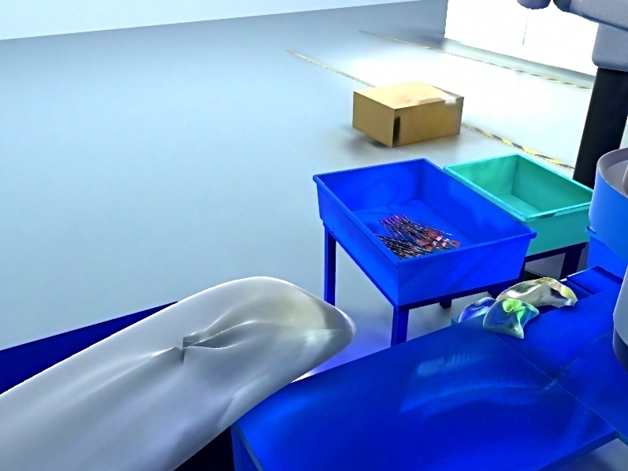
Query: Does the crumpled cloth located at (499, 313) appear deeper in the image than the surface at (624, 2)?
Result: no
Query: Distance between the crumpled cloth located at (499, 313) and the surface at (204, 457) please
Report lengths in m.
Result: 0.65m
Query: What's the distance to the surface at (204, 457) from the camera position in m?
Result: 1.15m
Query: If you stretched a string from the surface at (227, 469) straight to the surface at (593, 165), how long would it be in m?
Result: 1.70m
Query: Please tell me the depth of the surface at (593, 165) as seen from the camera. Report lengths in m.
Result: 2.20m
